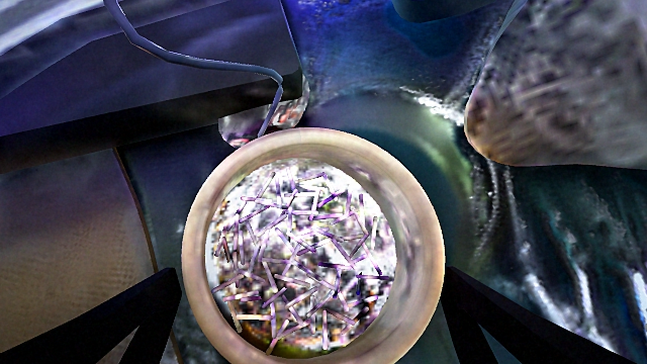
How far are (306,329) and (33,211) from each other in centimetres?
12.6

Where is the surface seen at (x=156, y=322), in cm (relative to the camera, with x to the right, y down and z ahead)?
(-5.4, 4.5, 9.1)

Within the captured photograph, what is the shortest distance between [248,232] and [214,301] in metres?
0.03

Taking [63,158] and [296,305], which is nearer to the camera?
[296,305]

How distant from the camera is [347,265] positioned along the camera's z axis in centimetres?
10.4

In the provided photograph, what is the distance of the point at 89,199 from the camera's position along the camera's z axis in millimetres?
123

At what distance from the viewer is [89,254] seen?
11.7cm

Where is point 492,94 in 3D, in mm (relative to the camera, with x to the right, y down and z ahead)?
(71, -37, 119)

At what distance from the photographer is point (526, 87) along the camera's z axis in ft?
0.38

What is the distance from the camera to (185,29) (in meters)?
0.12

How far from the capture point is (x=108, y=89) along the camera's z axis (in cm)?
10.9

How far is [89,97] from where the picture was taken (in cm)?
10.8

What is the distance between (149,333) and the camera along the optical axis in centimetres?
8.9

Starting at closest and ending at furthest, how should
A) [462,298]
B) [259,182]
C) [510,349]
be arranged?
[510,349] < [462,298] < [259,182]

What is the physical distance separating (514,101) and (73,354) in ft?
0.53

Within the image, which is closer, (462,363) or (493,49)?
(462,363)

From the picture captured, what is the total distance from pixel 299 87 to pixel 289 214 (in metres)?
0.06
